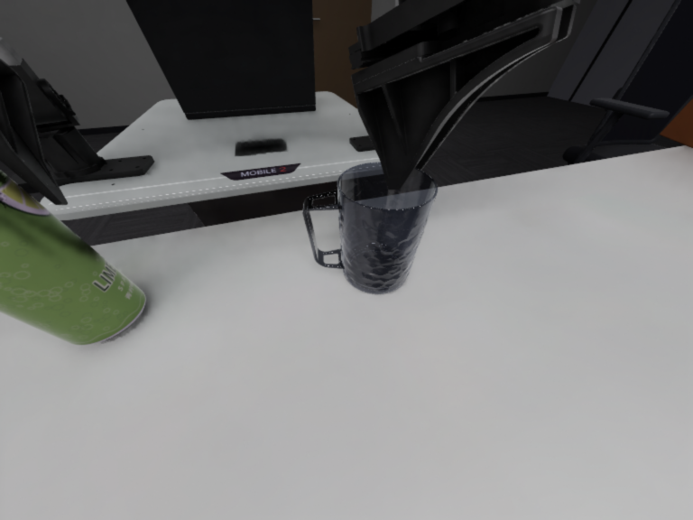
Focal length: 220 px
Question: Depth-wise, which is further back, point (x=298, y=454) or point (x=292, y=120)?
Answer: point (x=292, y=120)

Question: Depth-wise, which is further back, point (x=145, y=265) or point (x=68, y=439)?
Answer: point (x=145, y=265)

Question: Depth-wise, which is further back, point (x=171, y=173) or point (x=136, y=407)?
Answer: point (x=171, y=173)

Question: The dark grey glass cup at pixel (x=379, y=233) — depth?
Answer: 0.156m

